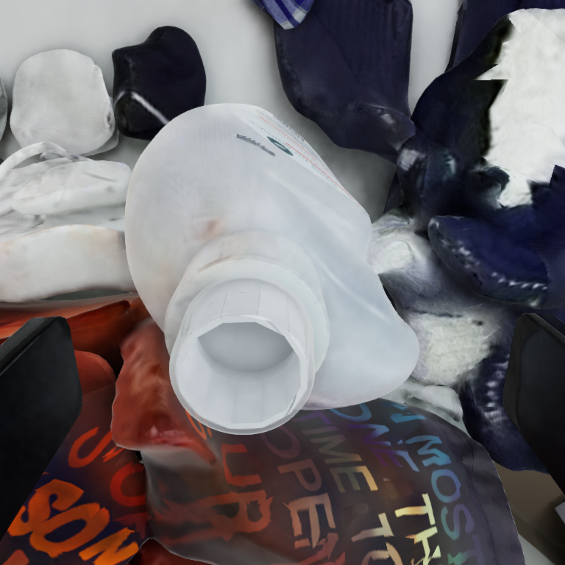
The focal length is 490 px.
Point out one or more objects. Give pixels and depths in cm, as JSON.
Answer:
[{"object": "laundry detergent jug", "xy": [207, 205], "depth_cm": 20.0}, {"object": "black sock", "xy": [156, 68], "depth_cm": 35.3}, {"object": "smooth navy garment", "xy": [334, 79], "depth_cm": 35.3}]

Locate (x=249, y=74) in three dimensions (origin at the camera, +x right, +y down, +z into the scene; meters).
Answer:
(-0.026, -0.167, 0.393)

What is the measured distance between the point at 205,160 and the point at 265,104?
20.8cm

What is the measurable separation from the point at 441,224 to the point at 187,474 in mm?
212

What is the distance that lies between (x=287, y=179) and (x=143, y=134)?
19.2 cm

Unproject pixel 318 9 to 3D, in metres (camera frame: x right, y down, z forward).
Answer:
(0.026, -0.199, 0.355)

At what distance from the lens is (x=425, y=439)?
0.331m

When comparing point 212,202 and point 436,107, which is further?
point 436,107

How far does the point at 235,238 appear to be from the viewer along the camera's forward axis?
0.181 m

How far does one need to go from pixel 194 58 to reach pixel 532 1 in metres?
0.236

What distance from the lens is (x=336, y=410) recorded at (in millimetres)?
340

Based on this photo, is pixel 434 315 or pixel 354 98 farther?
pixel 434 315

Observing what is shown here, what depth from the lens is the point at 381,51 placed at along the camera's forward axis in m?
0.358

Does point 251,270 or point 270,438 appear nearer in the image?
point 251,270

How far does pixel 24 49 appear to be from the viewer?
0.385 metres

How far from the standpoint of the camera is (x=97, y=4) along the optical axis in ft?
1.227

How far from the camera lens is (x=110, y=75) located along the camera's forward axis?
392 millimetres

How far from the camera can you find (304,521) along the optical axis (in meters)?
0.249
